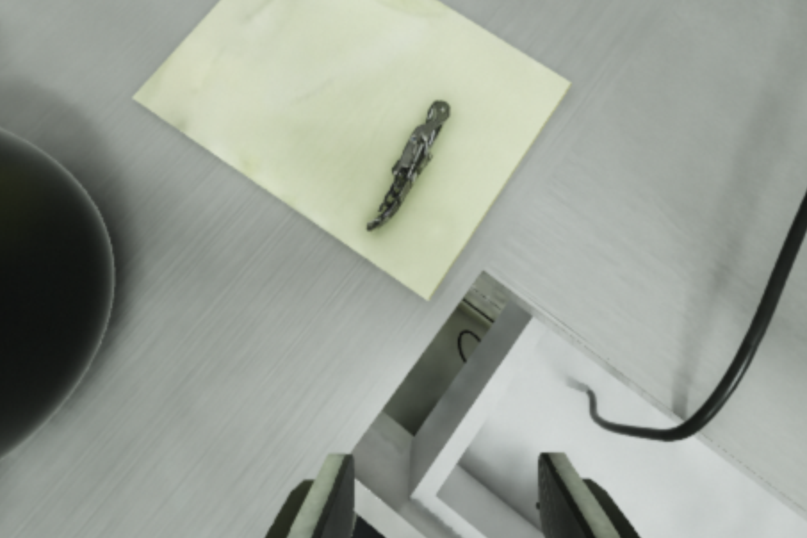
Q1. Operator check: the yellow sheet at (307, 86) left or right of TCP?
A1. left

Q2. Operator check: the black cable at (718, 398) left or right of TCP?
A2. right

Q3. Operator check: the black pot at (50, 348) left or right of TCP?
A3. left

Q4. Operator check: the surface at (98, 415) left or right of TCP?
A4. left

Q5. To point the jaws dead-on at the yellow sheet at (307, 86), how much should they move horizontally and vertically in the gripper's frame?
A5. 102 mm left / 191 mm up

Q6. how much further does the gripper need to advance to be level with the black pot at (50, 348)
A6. about 100 mm

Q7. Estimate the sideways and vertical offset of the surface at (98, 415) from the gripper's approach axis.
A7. 229 mm left / 51 mm down

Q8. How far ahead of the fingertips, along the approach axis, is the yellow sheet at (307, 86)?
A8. about 186 mm

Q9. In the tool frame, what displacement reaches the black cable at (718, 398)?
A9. 179 mm right / 32 mm down / 135 mm forward

